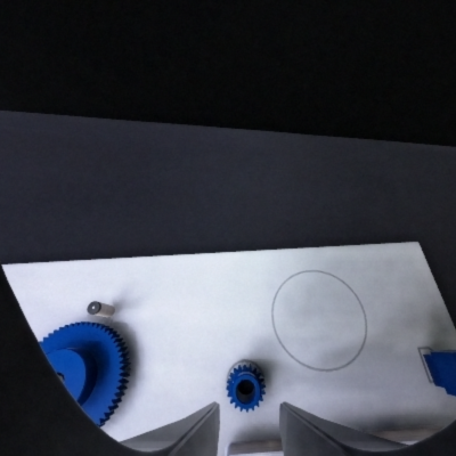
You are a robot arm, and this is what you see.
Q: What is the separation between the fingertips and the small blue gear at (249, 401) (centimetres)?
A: Around 2.7 centimeters.
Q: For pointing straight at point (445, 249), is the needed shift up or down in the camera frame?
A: Up.
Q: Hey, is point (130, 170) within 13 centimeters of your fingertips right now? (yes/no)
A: No.
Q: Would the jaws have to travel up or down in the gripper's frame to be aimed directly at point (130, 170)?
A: Up.
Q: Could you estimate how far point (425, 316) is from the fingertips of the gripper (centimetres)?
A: Around 13.5 centimeters.
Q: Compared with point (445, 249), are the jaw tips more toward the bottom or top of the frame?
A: Bottom.
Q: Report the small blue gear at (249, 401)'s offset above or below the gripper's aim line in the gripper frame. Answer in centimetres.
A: 1.7 centimeters down.
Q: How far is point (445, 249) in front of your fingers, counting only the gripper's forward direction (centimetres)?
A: Around 9.7 centimeters.
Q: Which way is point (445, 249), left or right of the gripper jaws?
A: Right.
